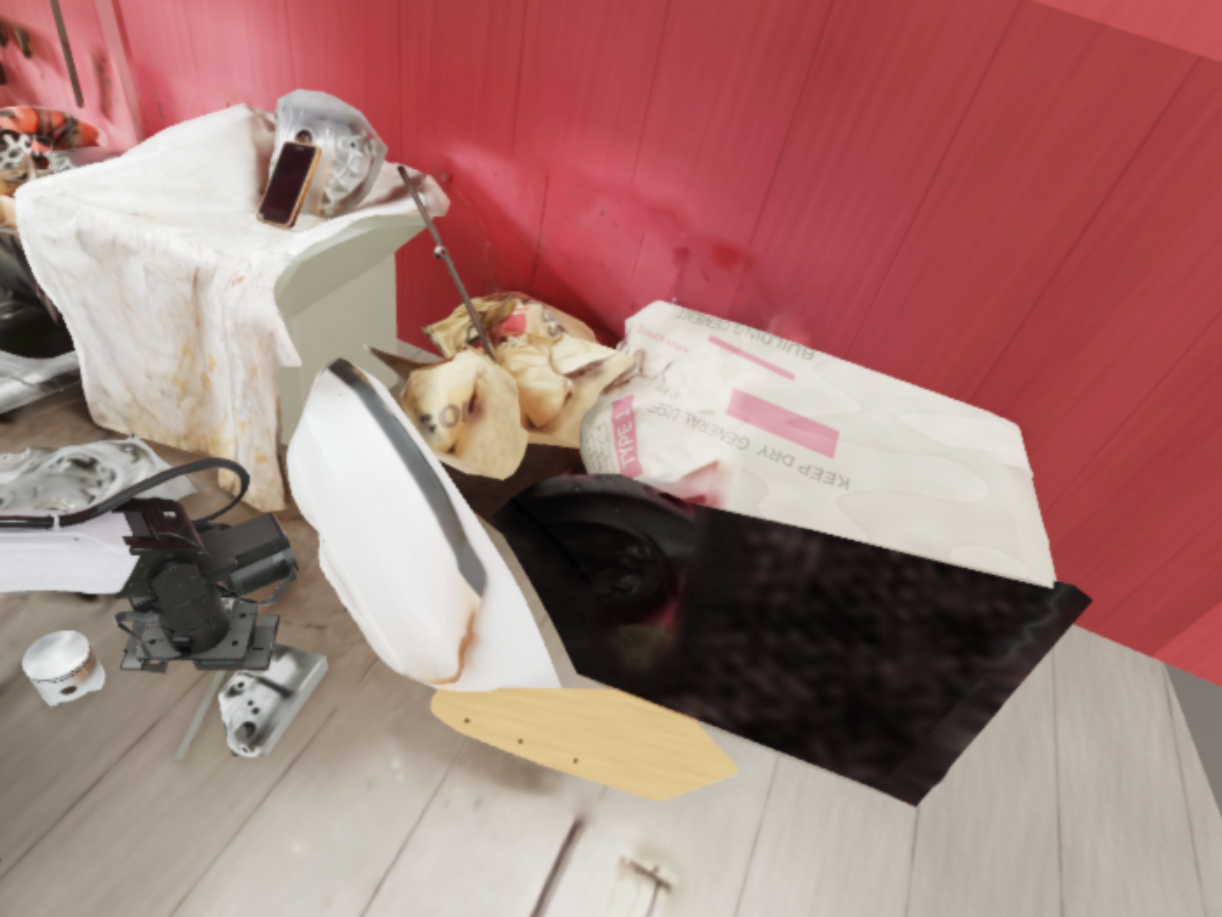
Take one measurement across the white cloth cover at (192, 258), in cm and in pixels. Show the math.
Actual size ~ 58.9 cm
Edge pixels: (116, 431), (260, 108)
Size in the image = sqrt((260 - 116)**2 + (431 - 108)**2) = 354 px
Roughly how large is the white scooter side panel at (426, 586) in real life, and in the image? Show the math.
Actual size ~ 45.3 cm
Edge pixels: (307, 401), (492, 689)
Size in the image = sqrt((492 - 307)**2 + (689 - 401)**2) = 342 px
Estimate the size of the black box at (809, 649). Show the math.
Actual size ~ 64.8 cm
Edge pixels: (530, 582), (1007, 698)
Size in the image = sqrt((1007 - 530)**2 + (698 - 582)**2) = 491 px
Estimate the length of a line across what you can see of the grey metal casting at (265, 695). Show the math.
Actual size ~ 9.5 cm
Edge pixels: (235, 674), (294, 716)
Size in the image = sqrt((294 - 235)**2 + (716 - 674)**2) = 72 px
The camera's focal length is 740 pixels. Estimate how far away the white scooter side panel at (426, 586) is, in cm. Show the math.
Depth = focal length * actual size / size in the image = 740 * 45.3 / 342 = 98.0 cm
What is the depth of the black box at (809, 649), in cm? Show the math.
Depth = focal length * actual size / size in the image = 740 * 64.8 / 491 = 97.7 cm
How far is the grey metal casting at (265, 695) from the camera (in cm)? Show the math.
Depth = focal length * actual size / size in the image = 740 * 9.5 / 72 = 97.6 cm
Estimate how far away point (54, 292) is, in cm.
106.4
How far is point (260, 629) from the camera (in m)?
0.813
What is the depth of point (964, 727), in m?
0.943
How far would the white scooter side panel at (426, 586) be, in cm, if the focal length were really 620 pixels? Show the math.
Depth = focal length * actual size / size in the image = 620 * 45.3 / 342 = 82.1 cm
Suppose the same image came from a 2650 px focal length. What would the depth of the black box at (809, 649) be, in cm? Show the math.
Depth = focal length * actual size / size in the image = 2650 * 64.8 / 491 = 349.7 cm
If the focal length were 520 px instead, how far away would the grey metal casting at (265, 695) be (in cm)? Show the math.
Depth = focal length * actual size / size in the image = 520 * 9.5 / 72 = 68.6 cm
